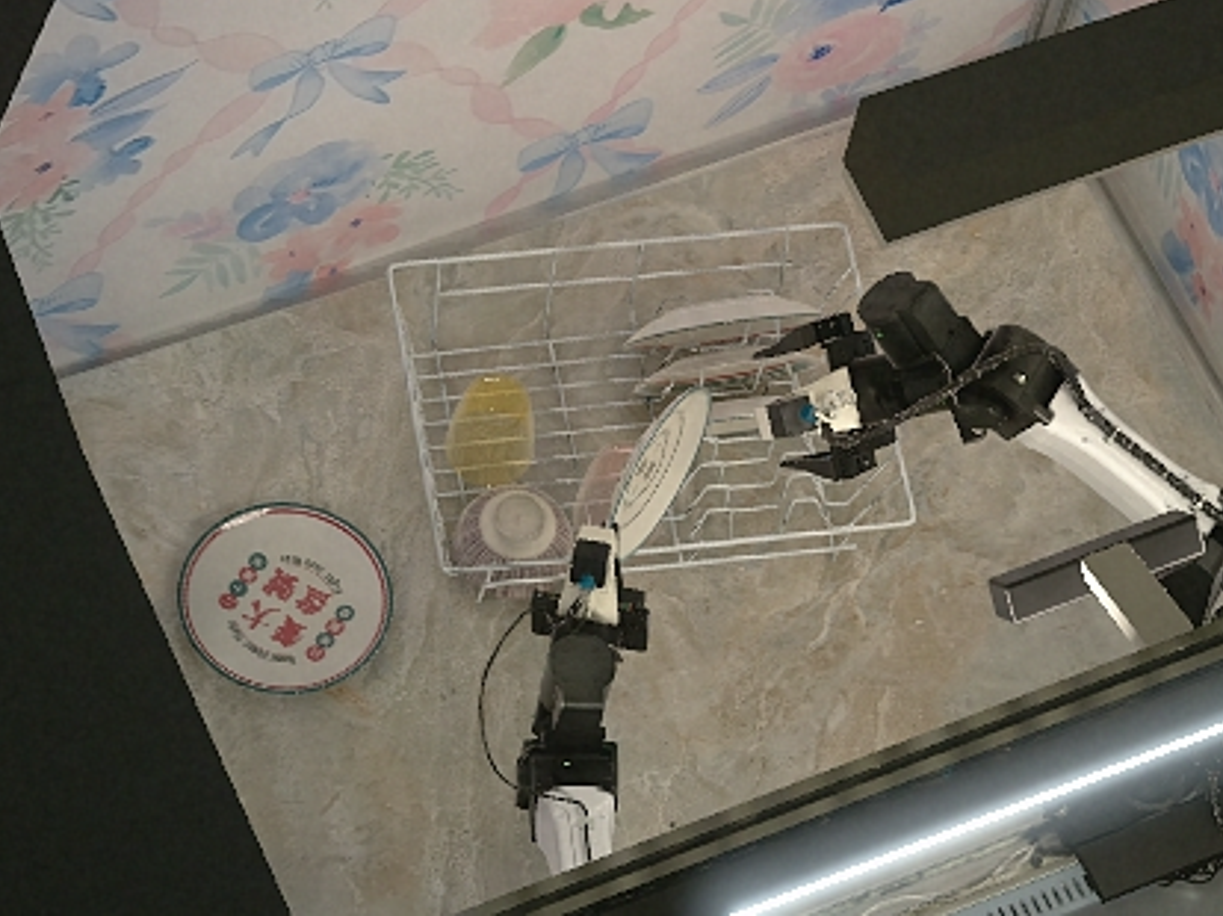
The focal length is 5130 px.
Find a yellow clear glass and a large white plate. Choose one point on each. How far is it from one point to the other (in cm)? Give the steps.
Yellow clear glass: pixel (503, 438), depth ≈ 471.7 cm
Large white plate: pixel (246, 598), depth ≈ 470.8 cm
Offset in the image plane ≈ 27.7 cm
Depth offset = 471.7 − 470.8 = 0.9 cm
Distance = √(offset in the image plane² + depth offset²) = √(27.7² + 0.9²) = 27.7 cm
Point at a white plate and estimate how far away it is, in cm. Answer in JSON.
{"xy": [677, 429], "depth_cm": 454.7}
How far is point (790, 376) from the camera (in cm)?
491.5
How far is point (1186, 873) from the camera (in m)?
4.71
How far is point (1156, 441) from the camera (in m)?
4.93
